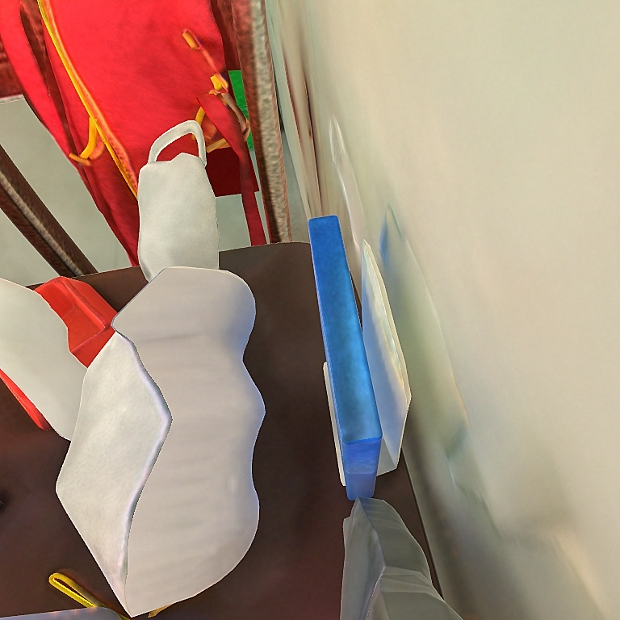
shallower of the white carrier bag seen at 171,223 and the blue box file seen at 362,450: The blue box file
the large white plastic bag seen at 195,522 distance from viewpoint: 244 millimeters
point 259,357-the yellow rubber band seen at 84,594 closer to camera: The yellow rubber band seen at 84,594
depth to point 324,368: 423 millimeters
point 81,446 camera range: 259 millimeters
